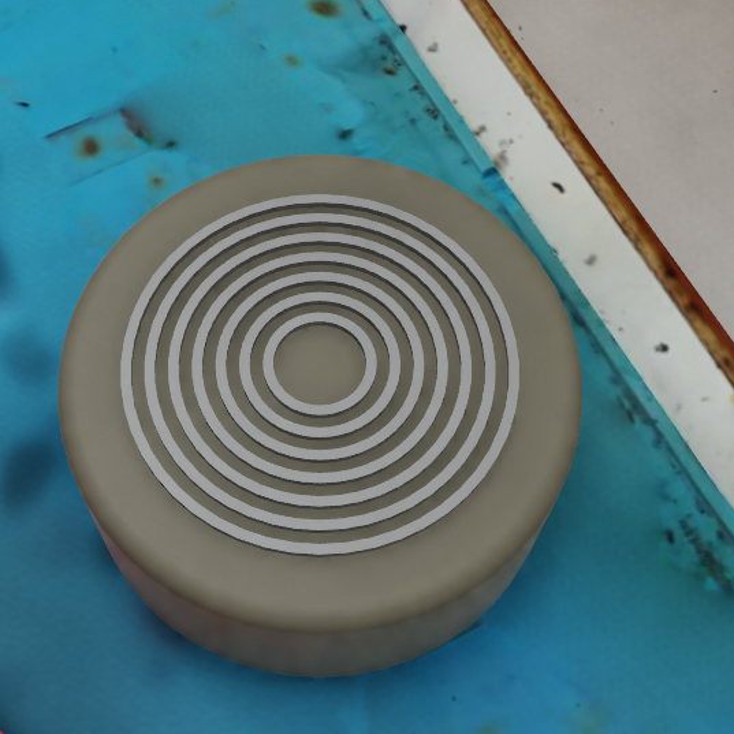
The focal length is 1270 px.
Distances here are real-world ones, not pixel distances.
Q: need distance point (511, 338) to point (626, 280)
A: Around 0.089 m
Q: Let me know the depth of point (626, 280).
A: Around 0.375 m
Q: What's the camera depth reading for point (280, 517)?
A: Around 0.277 m
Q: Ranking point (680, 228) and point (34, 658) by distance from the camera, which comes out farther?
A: Point (680, 228)
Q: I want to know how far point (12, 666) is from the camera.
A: Around 0.317 m
